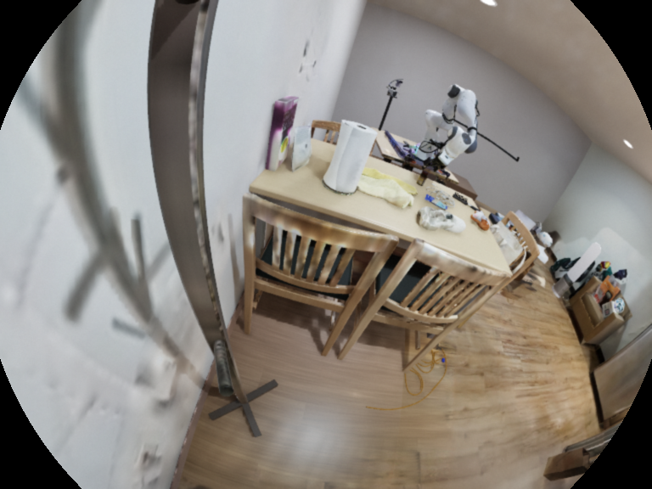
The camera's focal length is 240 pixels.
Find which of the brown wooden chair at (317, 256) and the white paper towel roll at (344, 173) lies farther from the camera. The white paper towel roll.
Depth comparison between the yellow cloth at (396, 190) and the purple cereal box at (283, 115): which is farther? The yellow cloth.
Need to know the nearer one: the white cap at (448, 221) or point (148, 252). Point (148, 252).
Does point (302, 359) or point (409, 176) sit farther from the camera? Point (409, 176).
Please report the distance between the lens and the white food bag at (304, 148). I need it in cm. 104.0 centimeters.
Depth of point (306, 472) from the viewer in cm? 74.1 centimeters.
